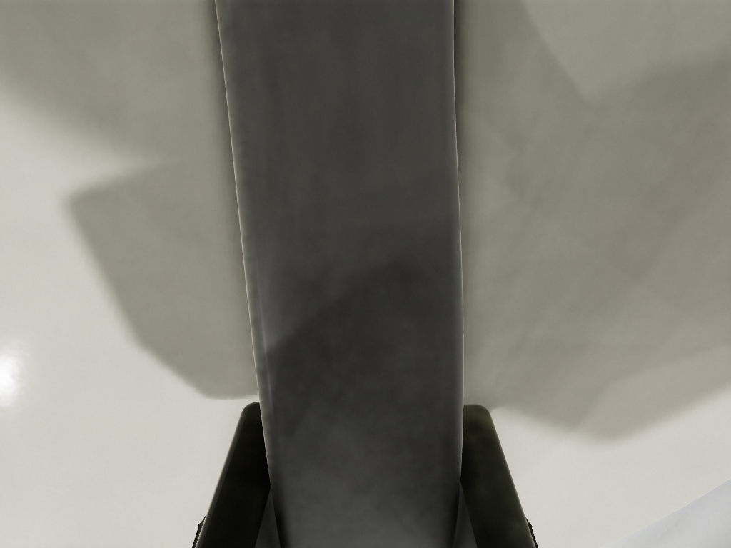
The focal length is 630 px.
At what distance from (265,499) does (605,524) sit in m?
0.111

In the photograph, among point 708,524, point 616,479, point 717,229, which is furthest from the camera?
point 708,524

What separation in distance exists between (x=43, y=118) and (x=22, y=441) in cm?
6.1

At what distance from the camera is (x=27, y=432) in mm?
102

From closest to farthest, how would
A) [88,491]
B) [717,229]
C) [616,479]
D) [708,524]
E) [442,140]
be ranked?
[442,140] → [717,229] → [88,491] → [616,479] → [708,524]

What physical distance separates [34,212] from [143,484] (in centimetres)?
6.1

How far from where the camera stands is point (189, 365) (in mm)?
95

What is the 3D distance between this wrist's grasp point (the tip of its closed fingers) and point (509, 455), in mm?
42

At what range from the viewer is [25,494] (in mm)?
113

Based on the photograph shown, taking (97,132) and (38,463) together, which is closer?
(97,132)

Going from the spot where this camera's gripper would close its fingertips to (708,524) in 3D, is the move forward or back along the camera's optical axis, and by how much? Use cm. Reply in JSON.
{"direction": "forward", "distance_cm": 35.4}

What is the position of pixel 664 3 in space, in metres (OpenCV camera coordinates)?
(0.032, -0.029, 0.067)

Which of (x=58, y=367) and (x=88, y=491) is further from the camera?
(x=88, y=491)

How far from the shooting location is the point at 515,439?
0.395ft

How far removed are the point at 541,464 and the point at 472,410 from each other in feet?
0.166

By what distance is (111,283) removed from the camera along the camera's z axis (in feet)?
0.273

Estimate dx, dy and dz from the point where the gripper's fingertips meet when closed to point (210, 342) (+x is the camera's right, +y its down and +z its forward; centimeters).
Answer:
(-2.3, -1.7, -0.2)

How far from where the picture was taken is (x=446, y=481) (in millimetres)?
71

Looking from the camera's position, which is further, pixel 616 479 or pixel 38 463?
pixel 616 479

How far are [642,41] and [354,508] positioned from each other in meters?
0.061

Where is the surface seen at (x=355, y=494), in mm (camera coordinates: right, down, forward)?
(-1, 25, 70)

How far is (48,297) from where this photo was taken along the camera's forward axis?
84 mm

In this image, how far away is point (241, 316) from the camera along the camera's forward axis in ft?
0.295

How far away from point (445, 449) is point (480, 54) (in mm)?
43

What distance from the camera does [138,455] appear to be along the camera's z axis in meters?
0.109

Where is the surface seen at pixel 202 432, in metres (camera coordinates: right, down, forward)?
(-0.028, 0.027, 0.107)

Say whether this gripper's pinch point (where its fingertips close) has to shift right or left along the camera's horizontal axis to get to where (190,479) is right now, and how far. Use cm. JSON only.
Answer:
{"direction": "left", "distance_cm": 3.2}
